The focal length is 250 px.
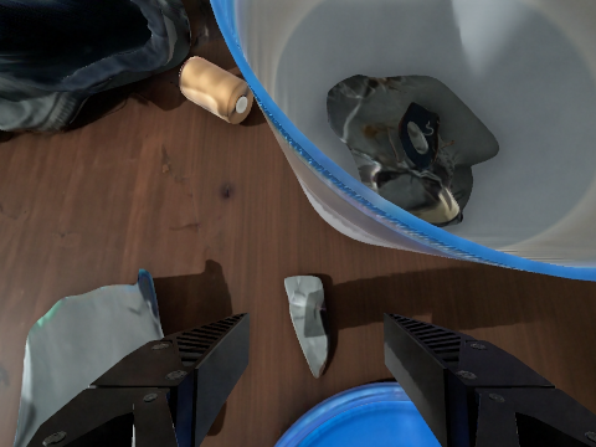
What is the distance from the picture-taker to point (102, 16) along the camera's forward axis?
20.9cm

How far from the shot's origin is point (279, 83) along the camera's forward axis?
13.0 centimetres

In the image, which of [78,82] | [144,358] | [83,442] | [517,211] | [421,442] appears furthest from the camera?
[78,82]

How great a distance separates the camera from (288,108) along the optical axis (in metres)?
0.150

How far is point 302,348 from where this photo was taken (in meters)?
0.168

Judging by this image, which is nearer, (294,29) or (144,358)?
(144,358)

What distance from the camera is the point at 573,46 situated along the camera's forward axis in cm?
11.9

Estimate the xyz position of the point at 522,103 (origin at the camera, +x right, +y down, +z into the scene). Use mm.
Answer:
(138, -73, 146)

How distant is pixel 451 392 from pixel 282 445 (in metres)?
0.122

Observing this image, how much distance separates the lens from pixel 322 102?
197 millimetres

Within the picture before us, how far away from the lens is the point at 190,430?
7.7 cm

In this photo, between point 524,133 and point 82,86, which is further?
point 82,86

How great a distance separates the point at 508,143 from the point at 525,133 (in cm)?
1.1

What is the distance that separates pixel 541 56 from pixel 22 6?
12.21 inches

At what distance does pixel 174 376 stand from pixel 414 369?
8.5 centimetres

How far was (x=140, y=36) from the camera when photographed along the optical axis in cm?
22.5

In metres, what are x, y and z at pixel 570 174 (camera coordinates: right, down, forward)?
(0.130, -0.024, 0.113)
